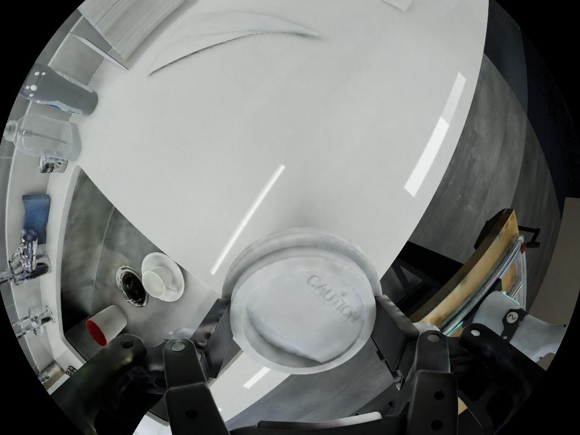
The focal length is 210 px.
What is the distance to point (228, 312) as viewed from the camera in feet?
0.289

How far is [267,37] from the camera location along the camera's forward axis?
19.8 cm

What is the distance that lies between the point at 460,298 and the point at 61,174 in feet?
3.182

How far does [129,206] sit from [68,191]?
0.619 feet

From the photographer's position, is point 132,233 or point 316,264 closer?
point 316,264

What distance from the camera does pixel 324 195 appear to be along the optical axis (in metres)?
0.224

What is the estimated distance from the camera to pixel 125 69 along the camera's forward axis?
192mm

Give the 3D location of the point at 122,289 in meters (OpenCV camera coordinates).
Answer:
(-0.461, 0.199, 0.411)

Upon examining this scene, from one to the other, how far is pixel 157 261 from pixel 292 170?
38.1 centimetres

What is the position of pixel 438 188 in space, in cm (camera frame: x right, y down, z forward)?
(98.0, -18.9, 110.4)

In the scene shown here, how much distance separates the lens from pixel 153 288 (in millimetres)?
371

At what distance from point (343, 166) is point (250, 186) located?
4.17 inches

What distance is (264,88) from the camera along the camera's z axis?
0.208 meters

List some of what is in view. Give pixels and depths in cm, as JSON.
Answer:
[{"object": "white plastic cup lid", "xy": [288, 288], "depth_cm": 8.8}, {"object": "clear pump soap bottle", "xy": [67, 150], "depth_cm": 17.3}, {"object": "white teacup", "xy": [162, 280], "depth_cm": 34.9}, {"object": "white napkin", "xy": [195, 29], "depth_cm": 18.9}, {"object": "dish soap bottle", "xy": [84, 109], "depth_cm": 17.3}, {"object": "white mug", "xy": [116, 321], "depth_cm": 37.3}]

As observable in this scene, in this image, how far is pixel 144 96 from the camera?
0.660ft

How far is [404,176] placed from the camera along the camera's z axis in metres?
0.224

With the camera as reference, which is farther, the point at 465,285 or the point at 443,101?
the point at 465,285

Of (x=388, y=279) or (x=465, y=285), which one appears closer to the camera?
(x=465, y=285)
